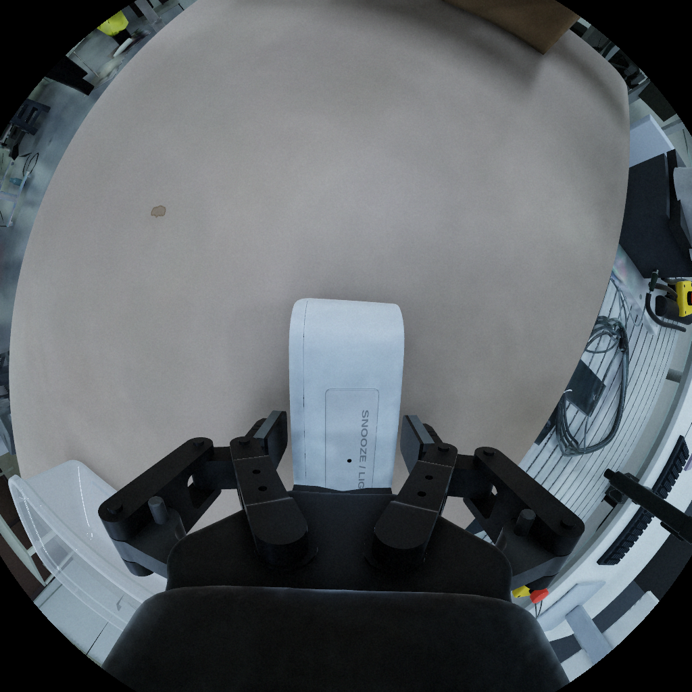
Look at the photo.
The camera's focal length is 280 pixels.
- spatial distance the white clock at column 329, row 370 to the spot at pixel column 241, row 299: 100 mm
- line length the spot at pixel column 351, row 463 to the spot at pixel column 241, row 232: 158 mm
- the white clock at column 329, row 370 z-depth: 109 mm
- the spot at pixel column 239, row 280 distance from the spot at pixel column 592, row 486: 704 mm
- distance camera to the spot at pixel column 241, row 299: 175 mm
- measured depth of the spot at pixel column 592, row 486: 366 mm
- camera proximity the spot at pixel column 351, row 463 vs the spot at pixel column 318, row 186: the spot at pixel column 351, row 463
